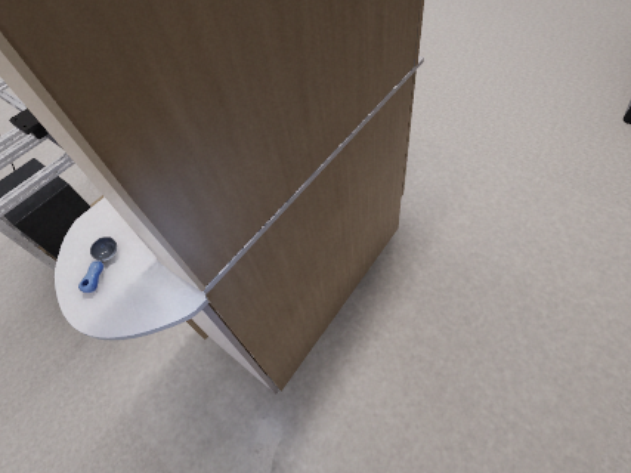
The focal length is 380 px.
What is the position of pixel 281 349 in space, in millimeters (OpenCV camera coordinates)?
(-75, 245, 867)

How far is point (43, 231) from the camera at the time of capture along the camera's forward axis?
1.023 m

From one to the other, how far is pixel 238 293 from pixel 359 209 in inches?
14.67

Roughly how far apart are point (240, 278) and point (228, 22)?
359mm

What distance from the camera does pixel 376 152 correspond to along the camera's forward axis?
2.582 ft

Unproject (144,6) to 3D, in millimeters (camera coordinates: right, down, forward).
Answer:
(-133, -178, 277)

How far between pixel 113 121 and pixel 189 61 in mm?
88

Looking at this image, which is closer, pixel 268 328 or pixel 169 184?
pixel 169 184

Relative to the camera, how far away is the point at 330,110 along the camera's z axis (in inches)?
22.17

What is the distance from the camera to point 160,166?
0.364 m

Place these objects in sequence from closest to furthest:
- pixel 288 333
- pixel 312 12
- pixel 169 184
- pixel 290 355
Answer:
1. pixel 169 184
2. pixel 312 12
3. pixel 288 333
4. pixel 290 355

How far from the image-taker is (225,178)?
1.468 feet

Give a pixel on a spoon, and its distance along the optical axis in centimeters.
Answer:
[104, 249], 57.0 centimeters

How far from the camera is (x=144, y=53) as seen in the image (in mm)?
296

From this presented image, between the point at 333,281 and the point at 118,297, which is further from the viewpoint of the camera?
the point at 333,281

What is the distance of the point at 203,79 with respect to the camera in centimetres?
35.3

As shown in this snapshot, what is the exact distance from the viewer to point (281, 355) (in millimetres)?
884

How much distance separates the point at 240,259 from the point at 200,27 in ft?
1.054
